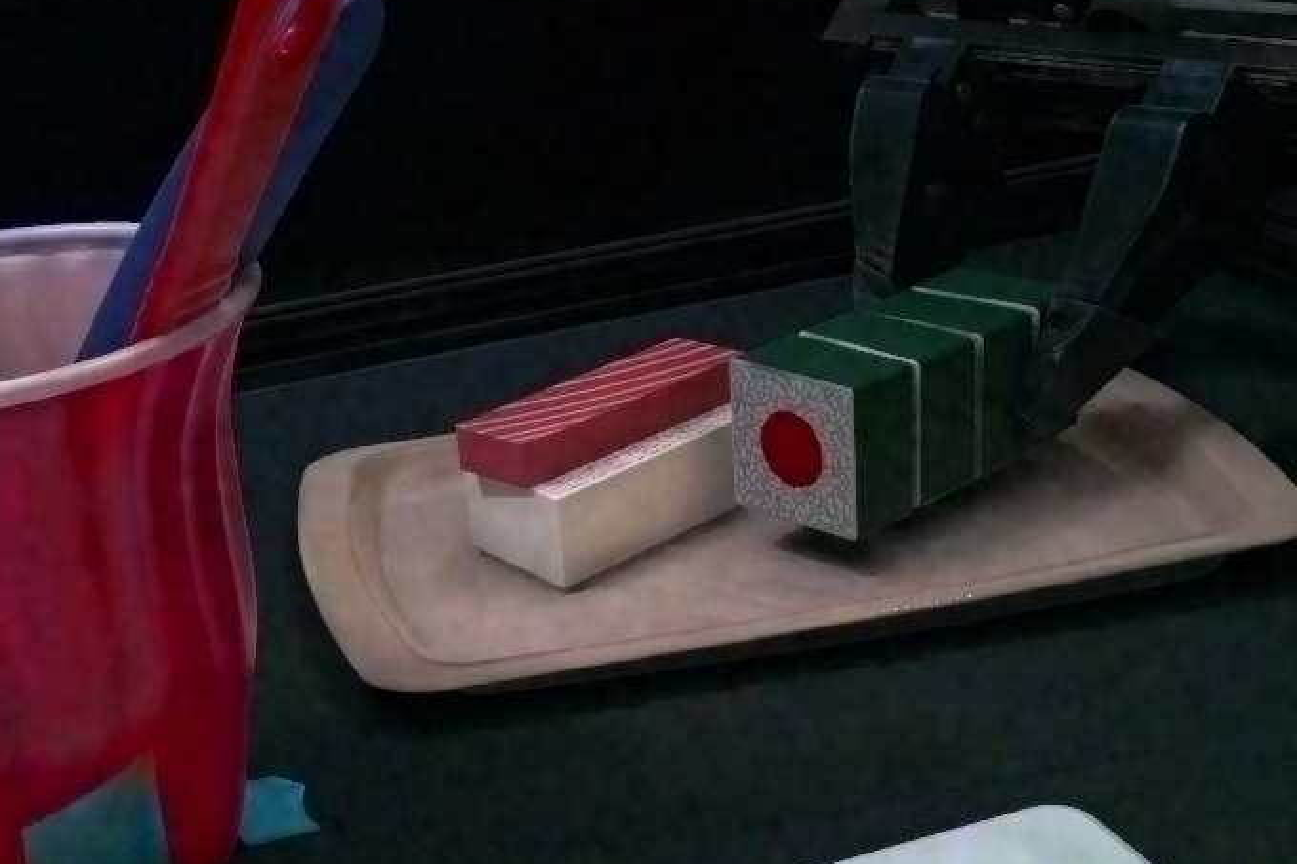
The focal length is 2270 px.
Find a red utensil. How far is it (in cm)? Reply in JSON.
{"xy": [197, 262], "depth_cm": 35.6}
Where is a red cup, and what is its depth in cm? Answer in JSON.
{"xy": [88, 695], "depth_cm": 37.6}
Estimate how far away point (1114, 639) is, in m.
0.483
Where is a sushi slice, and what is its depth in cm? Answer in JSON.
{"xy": [857, 470], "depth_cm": 50.0}
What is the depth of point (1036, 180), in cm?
77.3
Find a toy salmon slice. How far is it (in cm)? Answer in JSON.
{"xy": [695, 380], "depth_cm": 54.8}
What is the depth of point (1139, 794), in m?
0.423
